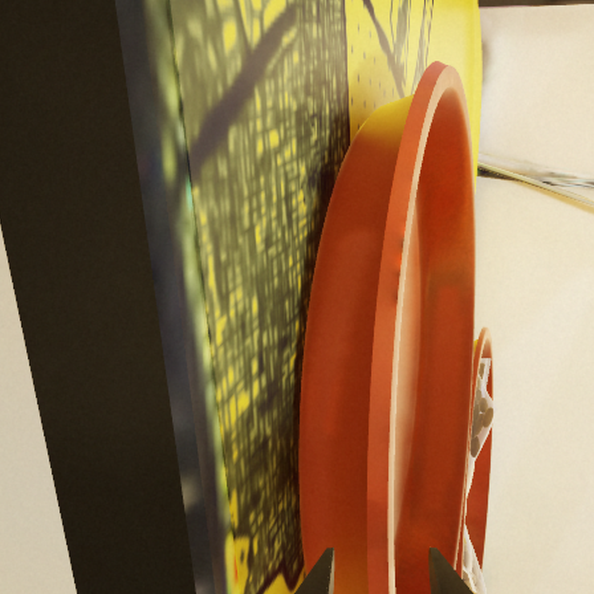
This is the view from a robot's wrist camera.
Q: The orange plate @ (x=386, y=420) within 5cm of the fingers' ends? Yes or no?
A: yes
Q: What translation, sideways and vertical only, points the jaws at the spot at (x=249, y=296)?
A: 3.1cm left / 6.2cm up
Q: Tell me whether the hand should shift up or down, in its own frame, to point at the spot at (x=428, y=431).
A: down
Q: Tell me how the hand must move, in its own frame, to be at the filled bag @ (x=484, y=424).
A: 7.2cm right / 8.5cm down / 27.9cm forward
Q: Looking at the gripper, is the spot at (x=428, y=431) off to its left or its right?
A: right
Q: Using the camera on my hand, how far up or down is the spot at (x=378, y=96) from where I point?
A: 11.4cm up
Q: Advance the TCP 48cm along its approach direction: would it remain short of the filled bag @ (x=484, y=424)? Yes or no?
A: no
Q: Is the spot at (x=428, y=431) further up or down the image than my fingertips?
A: up
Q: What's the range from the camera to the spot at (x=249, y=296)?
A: 16.7cm
